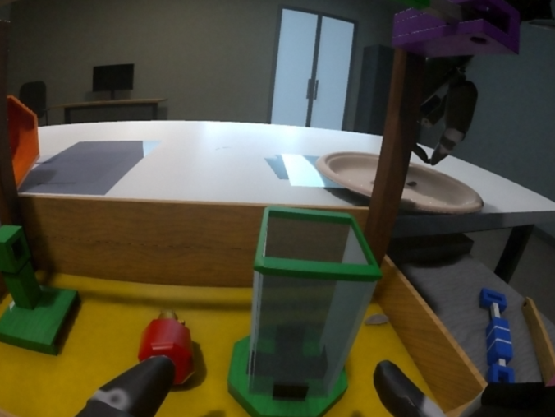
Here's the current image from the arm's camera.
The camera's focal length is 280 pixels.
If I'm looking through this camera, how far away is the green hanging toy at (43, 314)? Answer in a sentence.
The depth of the green hanging toy at (43, 314) is 12.3 cm.
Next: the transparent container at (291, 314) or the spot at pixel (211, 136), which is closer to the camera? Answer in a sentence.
Of the transparent container at (291, 314) and the spot at pixel (211, 136), the camera is closer to the transparent container at (291, 314).
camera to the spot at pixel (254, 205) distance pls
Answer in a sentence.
From where the picture was taken, the spot at pixel (254, 205) is about 18.5 cm away.
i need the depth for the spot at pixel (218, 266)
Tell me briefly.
The depth of the spot at pixel (218, 266) is 20.0 cm.
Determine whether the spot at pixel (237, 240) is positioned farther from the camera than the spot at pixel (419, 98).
yes
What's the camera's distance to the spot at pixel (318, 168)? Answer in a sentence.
The spot at pixel (318, 168) is at a depth of 31.0 cm.
